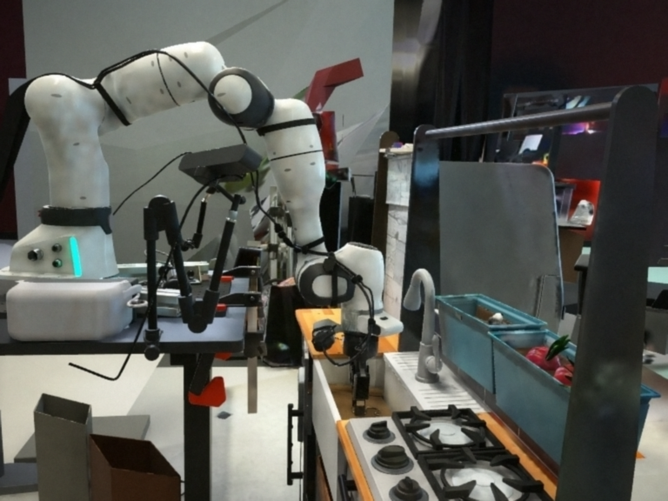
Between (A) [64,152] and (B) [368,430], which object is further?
(A) [64,152]

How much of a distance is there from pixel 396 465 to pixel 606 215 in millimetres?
429

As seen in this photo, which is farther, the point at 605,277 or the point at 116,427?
the point at 116,427

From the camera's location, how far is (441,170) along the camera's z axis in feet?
4.871

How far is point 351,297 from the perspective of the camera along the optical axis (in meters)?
1.137

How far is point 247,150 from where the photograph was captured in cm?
82.3

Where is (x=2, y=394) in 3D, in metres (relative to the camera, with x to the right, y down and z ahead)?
(-1.409, 0.611, 2.414)

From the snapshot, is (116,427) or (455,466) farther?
(116,427)

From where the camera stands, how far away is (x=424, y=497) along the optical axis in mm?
717

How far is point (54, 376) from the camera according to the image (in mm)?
2628

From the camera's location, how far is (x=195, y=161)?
90.7 centimetres

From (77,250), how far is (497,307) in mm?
816

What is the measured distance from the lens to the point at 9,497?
1.694 metres

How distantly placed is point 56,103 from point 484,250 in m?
1.073

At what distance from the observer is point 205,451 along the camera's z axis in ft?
4.059

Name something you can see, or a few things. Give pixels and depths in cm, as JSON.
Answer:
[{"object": "faucet spout", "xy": [428, 324], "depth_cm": 112.9}, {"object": "stove knob", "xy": [395, 460], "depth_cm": 78.4}]

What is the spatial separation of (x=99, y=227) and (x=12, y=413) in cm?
152.7

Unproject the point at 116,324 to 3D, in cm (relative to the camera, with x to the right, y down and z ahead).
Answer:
(-35.7, 12.2, 93.5)
